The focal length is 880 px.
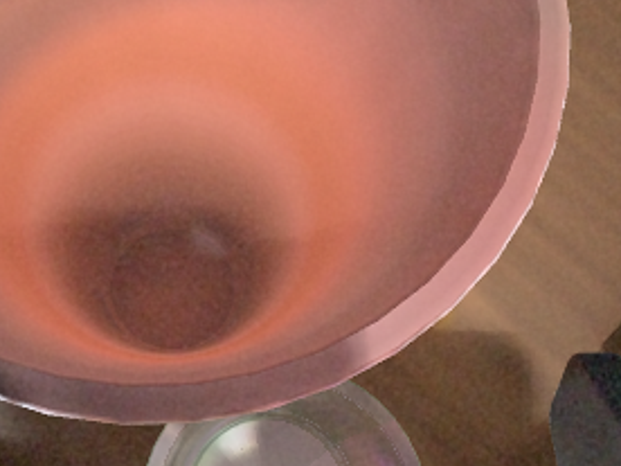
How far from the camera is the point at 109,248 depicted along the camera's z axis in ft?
0.770

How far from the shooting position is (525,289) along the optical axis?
26.4 cm

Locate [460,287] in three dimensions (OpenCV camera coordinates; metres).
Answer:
(0.014, 0.005, 0.089)

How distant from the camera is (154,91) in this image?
0.182 meters

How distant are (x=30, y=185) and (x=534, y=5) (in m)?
0.110

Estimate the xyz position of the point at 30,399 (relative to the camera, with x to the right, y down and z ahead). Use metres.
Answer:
(-0.026, 0.016, 0.081)

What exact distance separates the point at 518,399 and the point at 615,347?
32mm

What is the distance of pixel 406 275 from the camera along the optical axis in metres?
0.098

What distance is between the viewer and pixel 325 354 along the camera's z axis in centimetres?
8.5

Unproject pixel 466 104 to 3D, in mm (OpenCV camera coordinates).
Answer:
(19, -16, 111)

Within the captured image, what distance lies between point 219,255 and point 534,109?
0.164m

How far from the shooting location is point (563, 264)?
267 mm

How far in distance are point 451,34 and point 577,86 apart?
17.8 centimetres

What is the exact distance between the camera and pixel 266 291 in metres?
0.202

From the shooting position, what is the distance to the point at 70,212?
0.654 feet

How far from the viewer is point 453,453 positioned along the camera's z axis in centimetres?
25.0
